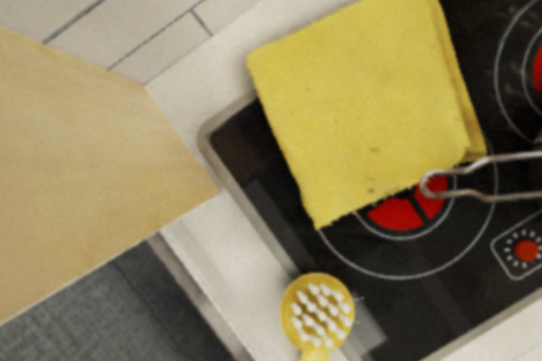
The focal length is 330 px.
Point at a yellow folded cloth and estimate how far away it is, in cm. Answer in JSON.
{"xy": [412, 105], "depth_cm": 17.4}
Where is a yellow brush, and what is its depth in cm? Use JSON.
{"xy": [310, 329], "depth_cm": 17.8}
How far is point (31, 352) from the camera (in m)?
0.17
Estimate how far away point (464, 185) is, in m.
0.19
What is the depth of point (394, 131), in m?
0.18
